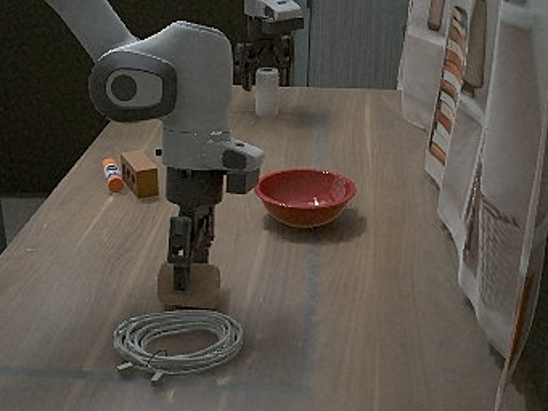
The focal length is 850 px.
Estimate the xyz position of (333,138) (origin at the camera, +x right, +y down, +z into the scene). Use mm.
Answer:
(122, -137, 1774)

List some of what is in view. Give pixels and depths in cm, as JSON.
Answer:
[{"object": "coiled cord", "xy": [219, 321], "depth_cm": 108.5}, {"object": "red bowl", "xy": [310, 203], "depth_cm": 145.8}, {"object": "white roll", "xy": [262, 95], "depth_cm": 188.2}, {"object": "orange brown block", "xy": [147, 177], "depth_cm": 147.1}]

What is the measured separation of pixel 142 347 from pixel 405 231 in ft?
1.699

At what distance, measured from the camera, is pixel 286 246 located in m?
1.317

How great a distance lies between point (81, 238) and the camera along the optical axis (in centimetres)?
133.4

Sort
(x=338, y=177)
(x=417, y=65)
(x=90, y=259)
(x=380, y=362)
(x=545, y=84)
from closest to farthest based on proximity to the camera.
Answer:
(x=545, y=84) → (x=380, y=362) → (x=90, y=259) → (x=338, y=177) → (x=417, y=65)

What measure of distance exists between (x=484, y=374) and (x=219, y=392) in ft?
1.033

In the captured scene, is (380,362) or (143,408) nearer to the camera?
(143,408)

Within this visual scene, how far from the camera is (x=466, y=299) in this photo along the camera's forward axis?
1.175m

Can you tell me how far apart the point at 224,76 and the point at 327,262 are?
35.2cm

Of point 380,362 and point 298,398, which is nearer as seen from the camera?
point 298,398

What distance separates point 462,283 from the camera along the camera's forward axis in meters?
1.154

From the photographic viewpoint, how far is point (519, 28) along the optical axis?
0.854 meters

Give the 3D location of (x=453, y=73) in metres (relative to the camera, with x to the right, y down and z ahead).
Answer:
(0.301, -0.222, 1.457)

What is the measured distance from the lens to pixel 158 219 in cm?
140.4

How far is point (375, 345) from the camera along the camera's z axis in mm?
1065

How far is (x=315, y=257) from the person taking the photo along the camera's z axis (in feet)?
4.210

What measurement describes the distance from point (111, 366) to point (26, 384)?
0.102 meters
